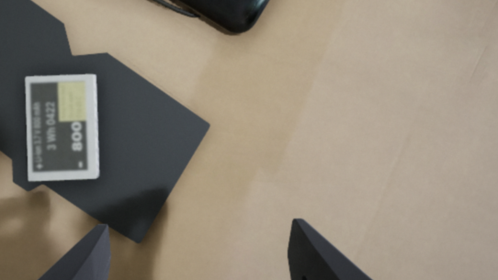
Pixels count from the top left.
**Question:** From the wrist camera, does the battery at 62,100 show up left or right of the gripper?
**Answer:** For the battery at 62,100, it's left.

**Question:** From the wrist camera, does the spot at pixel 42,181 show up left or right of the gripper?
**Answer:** For the spot at pixel 42,181, it's left.

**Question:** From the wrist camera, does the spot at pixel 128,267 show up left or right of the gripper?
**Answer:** For the spot at pixel 128,267, it's left.

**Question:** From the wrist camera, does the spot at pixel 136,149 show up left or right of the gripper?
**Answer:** For the spot at pixel 136,149, it's left.

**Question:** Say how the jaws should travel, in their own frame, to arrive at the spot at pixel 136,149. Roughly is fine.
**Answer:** It's 3 centimetres left, 2 centimetres down and 8 centimetres forward in the gripper's frame.

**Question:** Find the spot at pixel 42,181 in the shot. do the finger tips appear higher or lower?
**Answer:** In the shot, the finger tips appear lower than the spot at pixel 42,181.

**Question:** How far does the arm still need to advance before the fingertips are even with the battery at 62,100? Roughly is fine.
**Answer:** 8 centimetres more.

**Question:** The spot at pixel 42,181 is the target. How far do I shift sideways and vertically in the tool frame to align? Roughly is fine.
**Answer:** Shift 8 centimetres left and 3 centimetres down.

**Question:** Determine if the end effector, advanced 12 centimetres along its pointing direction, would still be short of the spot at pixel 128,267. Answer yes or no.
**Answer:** no

